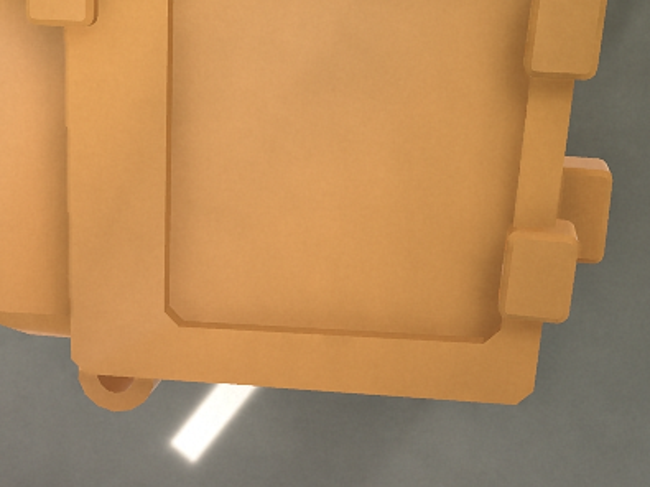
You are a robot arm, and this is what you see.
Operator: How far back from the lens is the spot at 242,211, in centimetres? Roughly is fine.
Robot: 12 cm
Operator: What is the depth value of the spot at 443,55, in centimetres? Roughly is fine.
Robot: 11 cm
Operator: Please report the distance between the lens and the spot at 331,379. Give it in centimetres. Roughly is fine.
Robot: 12 cm
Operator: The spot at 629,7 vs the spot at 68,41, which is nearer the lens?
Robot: the spot at 68,41
